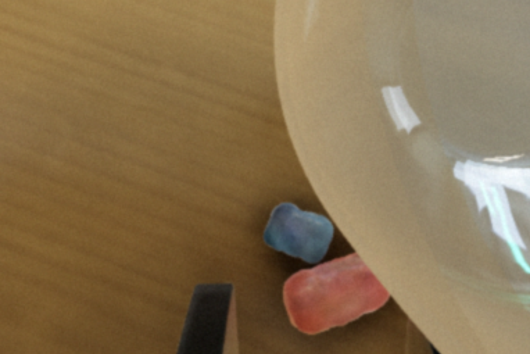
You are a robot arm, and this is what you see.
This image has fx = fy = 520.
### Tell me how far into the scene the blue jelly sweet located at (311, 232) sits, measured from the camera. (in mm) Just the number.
118

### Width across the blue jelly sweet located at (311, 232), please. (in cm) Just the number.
1.1

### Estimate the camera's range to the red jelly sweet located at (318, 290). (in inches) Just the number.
4.2

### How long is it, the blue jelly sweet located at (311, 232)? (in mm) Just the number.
15

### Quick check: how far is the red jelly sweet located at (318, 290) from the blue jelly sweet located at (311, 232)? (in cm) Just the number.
1.4

